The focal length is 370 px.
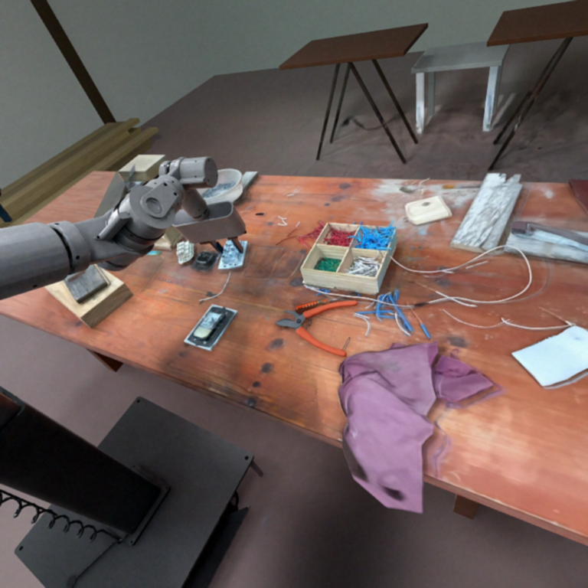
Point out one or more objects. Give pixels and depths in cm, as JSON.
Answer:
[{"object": "black framed socket plate", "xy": [213, 330], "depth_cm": 86.3}, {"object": "cream flat block", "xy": [428, 213], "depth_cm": 98.4}, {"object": "blue wires", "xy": [367, 244], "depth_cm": 92.8}, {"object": "purple cloth", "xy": [372, 440], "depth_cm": 58.3}]

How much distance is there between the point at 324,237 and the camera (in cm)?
96.1

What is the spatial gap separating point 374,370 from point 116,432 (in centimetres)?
111.7

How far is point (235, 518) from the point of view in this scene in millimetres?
1199

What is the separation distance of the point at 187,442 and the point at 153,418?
0.19 m

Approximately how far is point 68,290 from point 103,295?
0.473 feet

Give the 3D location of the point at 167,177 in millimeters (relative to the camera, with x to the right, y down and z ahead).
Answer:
(-235, -216, 679)

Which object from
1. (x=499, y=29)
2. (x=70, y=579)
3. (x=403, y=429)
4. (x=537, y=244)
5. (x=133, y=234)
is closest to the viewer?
(x=133, y=234)

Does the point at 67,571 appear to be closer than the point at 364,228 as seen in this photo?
No

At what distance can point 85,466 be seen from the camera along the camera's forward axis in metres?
0.90

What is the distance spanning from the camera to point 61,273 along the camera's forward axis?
0.43 meters

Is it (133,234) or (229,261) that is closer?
(133,234)

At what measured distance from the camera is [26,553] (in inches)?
44.50

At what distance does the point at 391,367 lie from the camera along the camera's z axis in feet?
2.16

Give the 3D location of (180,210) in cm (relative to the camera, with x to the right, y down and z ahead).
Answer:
(-28.1, -20.6, 90.7)

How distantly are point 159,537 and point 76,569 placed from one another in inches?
10.10

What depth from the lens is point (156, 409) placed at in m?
1.38

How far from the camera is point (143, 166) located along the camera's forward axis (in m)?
1.52
